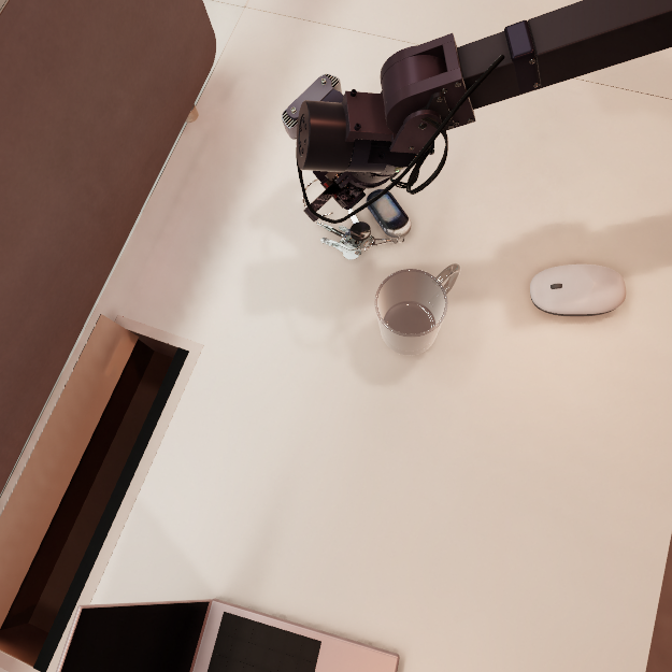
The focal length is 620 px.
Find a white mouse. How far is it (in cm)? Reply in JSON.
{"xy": [595, 289], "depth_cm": 69.3}
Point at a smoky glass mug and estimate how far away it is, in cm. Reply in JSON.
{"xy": [406, 322], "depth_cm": 73.2}
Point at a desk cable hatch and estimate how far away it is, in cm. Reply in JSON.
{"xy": [40, 476], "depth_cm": 70.7}
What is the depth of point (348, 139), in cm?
54.6
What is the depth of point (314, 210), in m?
0.64
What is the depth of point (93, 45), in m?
0.63
